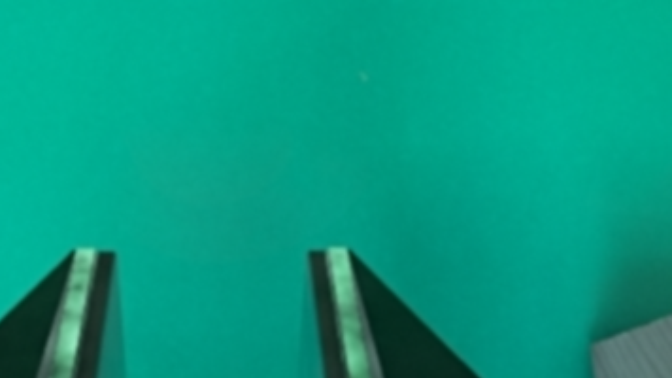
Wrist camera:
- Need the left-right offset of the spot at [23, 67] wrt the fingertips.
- Left by 70 mm.
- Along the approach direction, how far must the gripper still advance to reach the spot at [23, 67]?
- 227 mm.
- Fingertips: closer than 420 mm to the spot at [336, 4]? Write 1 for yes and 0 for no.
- 1
